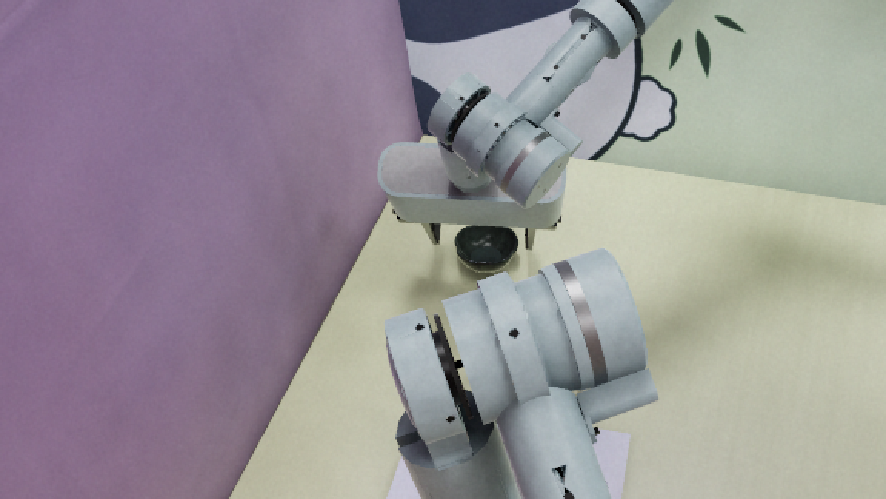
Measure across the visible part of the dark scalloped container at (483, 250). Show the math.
Real size ~ 6.3 cm
Edge pixels: (455, 247), (516, 250)
Size in the image = sqrt((516 - 455)**2 + (250 - 247)**2) = 61 px
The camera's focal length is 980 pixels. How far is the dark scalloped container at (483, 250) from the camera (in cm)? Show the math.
Distance = focal length * real size / size in the image = 980 * 6.3 / 61 = 101.2 cm
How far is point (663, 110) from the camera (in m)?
1.071
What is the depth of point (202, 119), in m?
0.715
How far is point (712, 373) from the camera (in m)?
0.920
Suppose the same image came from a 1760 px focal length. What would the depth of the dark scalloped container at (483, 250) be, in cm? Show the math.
Distance = focal length * real size / size in the image = 1760 * 6.3 / 61 = 181.8 cm
